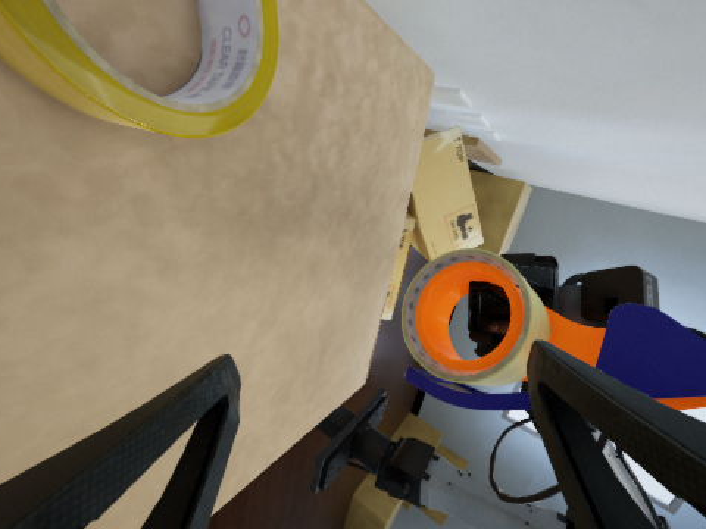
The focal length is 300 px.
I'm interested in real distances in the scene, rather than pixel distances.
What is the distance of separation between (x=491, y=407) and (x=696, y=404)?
0.08m

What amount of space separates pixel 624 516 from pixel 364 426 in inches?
21.73

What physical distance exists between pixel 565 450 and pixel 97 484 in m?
0.10

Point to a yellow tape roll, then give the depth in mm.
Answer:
(244, 72), 152 mm

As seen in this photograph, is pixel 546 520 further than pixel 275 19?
Yes

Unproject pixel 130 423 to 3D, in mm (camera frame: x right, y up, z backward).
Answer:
(-45, -33, -67)

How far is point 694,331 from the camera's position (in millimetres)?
109

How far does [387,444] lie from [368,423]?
0.05m

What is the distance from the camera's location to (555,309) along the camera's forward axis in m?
0.24

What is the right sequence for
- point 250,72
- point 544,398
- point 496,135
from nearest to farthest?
point 544,398, point 250,72, point 496,135

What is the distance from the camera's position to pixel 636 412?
5.3 centimetres

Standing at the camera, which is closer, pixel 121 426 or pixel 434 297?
pixel 121 426

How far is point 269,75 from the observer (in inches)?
6.26

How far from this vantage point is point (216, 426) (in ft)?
0.30

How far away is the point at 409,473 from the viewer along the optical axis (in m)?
0.47

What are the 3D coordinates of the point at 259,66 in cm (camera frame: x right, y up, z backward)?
(-4.4, 9.8, -15.3)

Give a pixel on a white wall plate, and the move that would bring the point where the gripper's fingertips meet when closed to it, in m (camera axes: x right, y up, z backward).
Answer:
[441,99], offset (0.178, 0.365, -0.489)

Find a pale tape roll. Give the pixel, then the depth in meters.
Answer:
(542, 331), 0.169 meters

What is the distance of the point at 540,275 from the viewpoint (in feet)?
0.75

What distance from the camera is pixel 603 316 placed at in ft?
0.67
